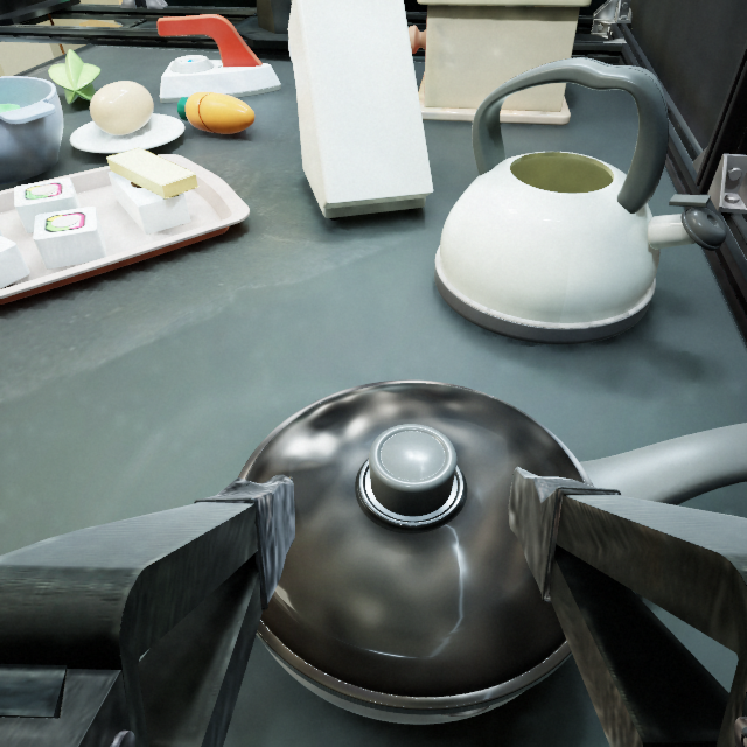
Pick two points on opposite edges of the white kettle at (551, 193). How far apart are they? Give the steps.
Actual size: about 14.0 cm
Edges: (502, 84), (616, 335)
Size in the image = sqrt((616 - 502)^2 + (335 - 84)^2) = 276 px
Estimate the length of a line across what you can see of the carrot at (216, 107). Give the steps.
Actual size: about 3.4 cm
Edges: (213, 132), (218, 93)
Size in the image = sqrt((218 - 213)^2 + (132 - 93)^2) = 39 px
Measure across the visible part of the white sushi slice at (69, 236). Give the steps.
Actual size: about 4.2 cm
Edges: (35, 243), (103, 231)
Size in the image = sqrt((103 - 35)^2 + (243 - 231)^2) = 69 px
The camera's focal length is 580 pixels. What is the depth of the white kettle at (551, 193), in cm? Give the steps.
Distance = focal length * actual size / size in the image = 580 * 14.0 / 276 = 29.4 cm
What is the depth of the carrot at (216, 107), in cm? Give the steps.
Distance = focal length * actual size / size in the image = 580 * 3.4 / 39 = 50.6 cm
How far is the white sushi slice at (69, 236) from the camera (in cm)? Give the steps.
Distance = focal length * actual size / size in the image = 580 * 4.2 / 69 = 35.3 cm
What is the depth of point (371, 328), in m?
0.321
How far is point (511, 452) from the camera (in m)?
0.193
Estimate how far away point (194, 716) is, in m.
0.087
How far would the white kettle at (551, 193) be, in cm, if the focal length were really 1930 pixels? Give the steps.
Distance = focal length * actual size / size in the image = 1930 * 14.0 / 276 = 97.9 cm
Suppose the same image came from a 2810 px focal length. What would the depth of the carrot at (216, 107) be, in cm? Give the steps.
Distance = focal length * actual size / size in the image = 2810 * 3.4 / 39 = 245.0 cm
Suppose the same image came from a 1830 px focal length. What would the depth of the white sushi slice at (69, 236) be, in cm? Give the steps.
Distance = focal length * actual size / size in the image = 1830 * 4.2 / 69 = 111.4 cm
